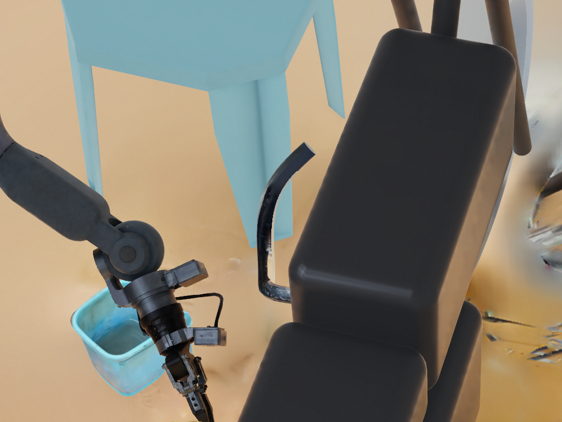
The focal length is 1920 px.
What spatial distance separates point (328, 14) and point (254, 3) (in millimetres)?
223

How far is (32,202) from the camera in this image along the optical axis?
293.8cm

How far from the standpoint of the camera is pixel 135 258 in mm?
2927

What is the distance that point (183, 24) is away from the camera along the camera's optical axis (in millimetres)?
3198

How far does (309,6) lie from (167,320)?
63.0 centimetres

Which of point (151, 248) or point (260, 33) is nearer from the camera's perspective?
point (151, 248)

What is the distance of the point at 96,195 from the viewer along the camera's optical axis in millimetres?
2980

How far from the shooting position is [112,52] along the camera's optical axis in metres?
3.171

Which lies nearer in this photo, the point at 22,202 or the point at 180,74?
the point at 22,202

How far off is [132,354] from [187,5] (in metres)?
0.590

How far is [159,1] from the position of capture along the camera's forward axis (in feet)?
10.619

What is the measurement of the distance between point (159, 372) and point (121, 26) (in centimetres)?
58.8

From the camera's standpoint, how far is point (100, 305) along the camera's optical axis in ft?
10.657

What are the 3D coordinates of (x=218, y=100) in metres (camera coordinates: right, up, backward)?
(-0.104, 0.182, -3.182)

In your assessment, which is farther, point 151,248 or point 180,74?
point 180,74

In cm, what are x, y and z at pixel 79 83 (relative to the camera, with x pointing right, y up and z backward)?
(-35.3, 22.4, -338.5)

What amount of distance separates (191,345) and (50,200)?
1.409 ft

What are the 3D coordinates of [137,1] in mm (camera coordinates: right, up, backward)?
(-242, 351, -3240)

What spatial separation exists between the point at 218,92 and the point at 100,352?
468 millimetres

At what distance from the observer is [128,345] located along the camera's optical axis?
3262mm

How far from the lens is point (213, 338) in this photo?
2906 mm
